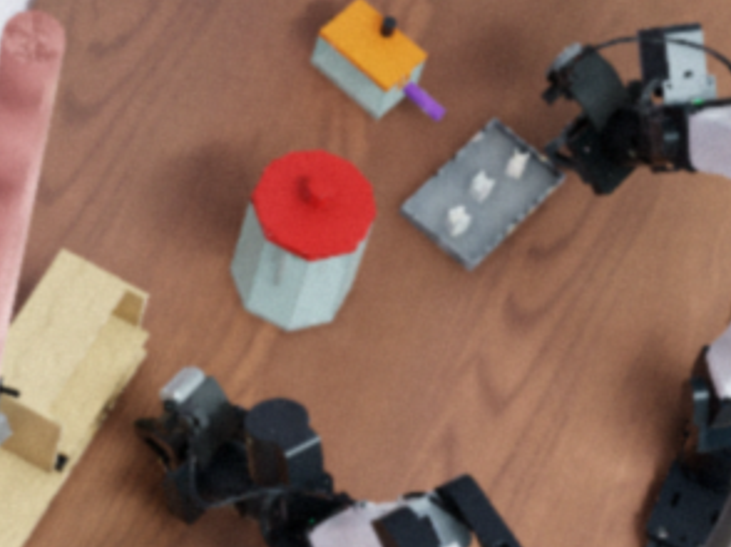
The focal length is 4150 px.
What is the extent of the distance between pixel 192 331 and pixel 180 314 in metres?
0.021

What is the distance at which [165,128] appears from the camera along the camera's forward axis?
13.004ft

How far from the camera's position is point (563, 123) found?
159.26 inches

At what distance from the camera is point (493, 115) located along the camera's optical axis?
4.036 meters

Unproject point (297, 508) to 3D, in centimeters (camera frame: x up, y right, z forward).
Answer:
(-20.5, -5.9, 361.6)

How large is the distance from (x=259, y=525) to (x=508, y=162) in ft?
1.841

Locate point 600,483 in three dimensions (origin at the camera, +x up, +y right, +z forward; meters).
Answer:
(-0.195, 0.218, 3.851)

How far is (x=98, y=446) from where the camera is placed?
12.402 ft

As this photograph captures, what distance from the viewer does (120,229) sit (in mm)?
3899

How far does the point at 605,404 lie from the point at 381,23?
42.6 centimetres

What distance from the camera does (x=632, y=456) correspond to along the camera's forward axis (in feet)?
12.704

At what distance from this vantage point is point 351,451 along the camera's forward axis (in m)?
3.823

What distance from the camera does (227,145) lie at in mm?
3966

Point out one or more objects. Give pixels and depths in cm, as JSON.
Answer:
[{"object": "red lid", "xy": [319, 212], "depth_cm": 377.8}, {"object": "grey tray", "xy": [486, 175], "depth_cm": 399.5}, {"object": "tall jar", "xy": [277, 282], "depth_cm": 381.3}, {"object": "container", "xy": [371, 75], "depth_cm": 396.5}]
